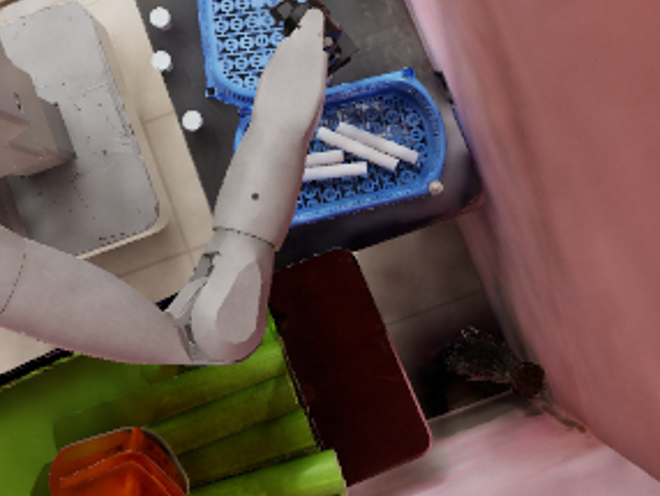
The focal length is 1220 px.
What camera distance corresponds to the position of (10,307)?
1462mm

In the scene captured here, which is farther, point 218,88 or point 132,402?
point 218,88

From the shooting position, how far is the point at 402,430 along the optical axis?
2.016 m

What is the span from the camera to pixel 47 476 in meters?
1.865

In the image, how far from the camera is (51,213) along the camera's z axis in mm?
2483

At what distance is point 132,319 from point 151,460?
13.55 inches

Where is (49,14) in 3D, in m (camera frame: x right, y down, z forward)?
(-0.574, -0.477, 2.479)

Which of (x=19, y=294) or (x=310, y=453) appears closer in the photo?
(x=19, y=294)

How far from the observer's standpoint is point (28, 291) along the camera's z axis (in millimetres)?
1462

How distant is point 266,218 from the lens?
1.619 metres

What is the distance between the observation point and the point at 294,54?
166.5 centimetres

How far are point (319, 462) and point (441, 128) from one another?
1.832ft

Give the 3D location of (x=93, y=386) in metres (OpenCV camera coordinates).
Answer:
(-0.373, 0.218, 1.929)

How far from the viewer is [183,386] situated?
1878mm

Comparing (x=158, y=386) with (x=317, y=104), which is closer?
(x=317, y=104)

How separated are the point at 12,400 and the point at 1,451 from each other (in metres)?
0.082

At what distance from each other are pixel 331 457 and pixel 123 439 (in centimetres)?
31.3
